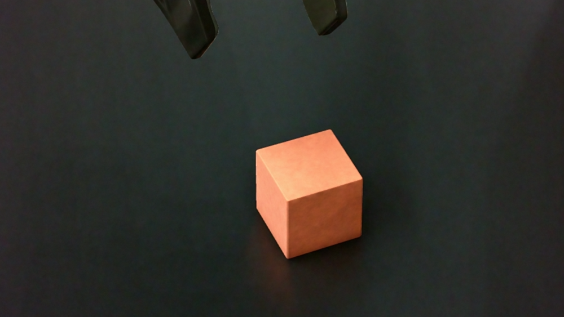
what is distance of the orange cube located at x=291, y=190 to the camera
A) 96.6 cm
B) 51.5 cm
A
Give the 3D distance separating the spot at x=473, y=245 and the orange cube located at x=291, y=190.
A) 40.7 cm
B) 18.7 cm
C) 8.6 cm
C
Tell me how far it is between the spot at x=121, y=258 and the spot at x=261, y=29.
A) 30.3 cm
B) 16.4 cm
B
